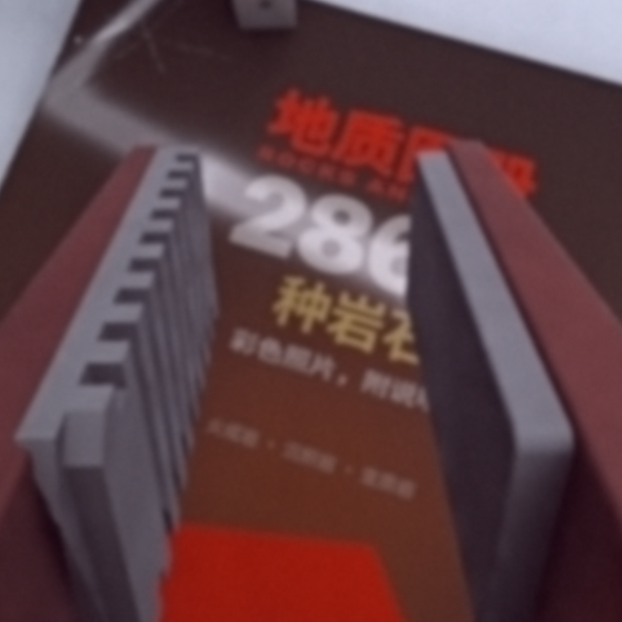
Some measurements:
How far back from the lens is pixel (615, 210)?
=> roughly 7.5 in
How far back from the lens is pixel (153, 199)?
=> roughly 2.3 in
How far back from the lens is pixel (550, 327)?
=> roughly 1.7 in
How far back from the lens is pixel (594, 428)?
=> roughly 1.4 in
